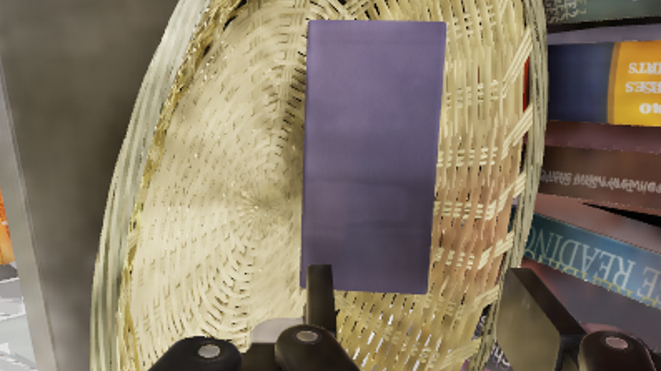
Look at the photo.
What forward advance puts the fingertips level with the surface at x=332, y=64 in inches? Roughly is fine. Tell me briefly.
1 inch in the pointing direction.
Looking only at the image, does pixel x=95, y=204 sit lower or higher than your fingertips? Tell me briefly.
Pixel x=95, y=204 is higher in the image.
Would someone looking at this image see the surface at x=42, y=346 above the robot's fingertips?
No.
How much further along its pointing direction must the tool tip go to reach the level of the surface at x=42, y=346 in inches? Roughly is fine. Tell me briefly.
About 1 inch.
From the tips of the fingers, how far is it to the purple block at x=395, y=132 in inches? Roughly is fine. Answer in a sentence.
It measures 2 inches.
